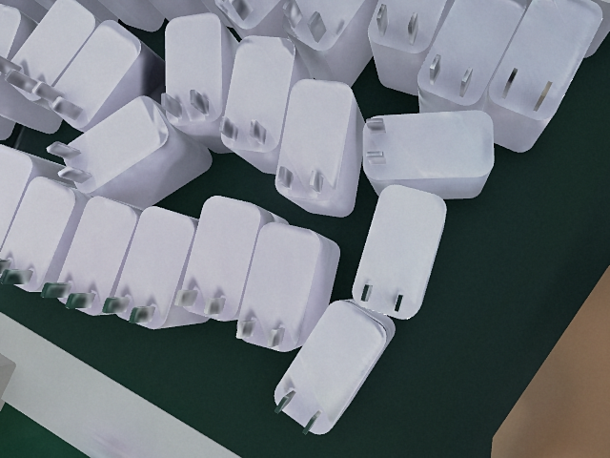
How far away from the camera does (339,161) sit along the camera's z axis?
0.758 feet

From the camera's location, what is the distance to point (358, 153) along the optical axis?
26.8cm

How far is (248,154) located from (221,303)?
66 mm

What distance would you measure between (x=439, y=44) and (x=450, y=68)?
0.01 m

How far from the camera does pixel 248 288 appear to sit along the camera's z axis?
234 mm

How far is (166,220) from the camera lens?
245 millimetres

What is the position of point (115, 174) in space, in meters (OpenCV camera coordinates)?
(-0.085, -0.024, 0.253)

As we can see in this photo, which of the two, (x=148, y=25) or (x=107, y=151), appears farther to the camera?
(x=148, y=25)

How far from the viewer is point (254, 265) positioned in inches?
9.22

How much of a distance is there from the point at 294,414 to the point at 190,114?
0.440 ft

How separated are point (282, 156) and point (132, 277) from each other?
0.08m

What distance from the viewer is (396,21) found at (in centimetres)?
23.2

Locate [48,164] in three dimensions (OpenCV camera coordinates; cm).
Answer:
(-12.5, -3.1, 27.6)

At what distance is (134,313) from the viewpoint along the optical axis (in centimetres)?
22.6

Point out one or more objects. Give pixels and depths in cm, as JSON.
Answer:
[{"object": "white block", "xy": [450, 146], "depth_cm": 22.2}]

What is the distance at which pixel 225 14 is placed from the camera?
0.25 m

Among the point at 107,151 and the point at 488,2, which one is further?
the point at 107,151

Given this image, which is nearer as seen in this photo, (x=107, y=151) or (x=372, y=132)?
(x=372, y=132)
